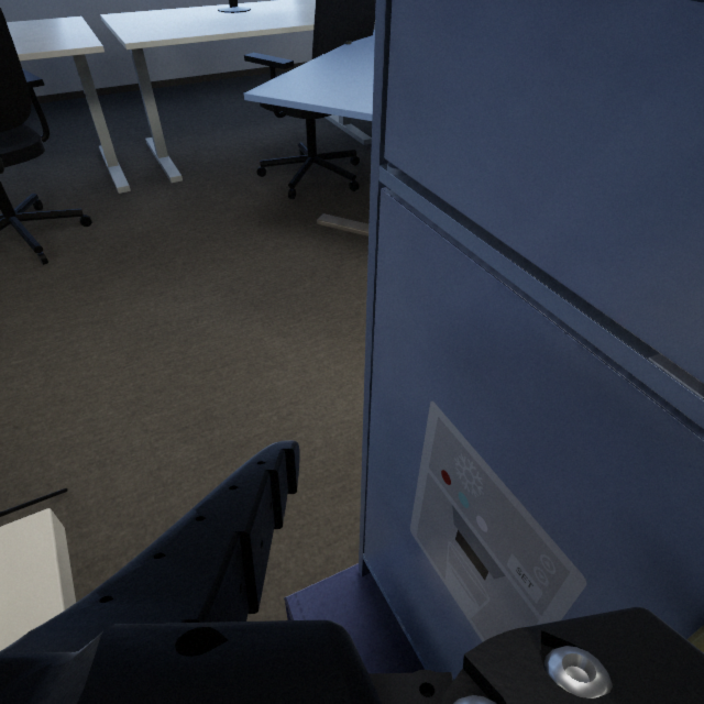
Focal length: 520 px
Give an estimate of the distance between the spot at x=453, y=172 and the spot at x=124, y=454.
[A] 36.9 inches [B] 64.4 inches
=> B
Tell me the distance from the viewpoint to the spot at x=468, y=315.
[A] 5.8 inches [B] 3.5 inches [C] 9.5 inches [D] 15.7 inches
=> C
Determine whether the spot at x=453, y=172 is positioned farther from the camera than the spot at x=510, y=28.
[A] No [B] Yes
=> B
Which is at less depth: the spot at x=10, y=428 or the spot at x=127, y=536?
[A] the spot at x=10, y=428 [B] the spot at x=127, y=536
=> B
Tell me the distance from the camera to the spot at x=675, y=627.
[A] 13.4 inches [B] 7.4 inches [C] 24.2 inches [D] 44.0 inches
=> B
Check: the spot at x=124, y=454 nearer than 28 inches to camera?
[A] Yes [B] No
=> B
